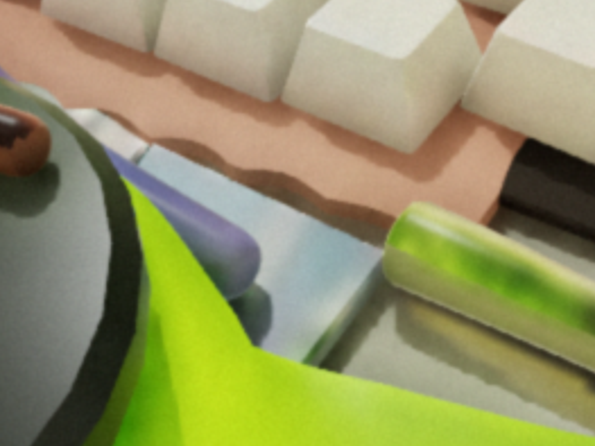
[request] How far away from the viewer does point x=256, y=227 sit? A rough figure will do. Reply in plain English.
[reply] Somewhere near 0.11 metres.
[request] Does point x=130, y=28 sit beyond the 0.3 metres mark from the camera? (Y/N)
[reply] N.
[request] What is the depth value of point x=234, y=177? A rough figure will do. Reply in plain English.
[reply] Roughly 0.12 metres.
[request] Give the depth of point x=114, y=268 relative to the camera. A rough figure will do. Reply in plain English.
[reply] About 0.08 metres from the camera.
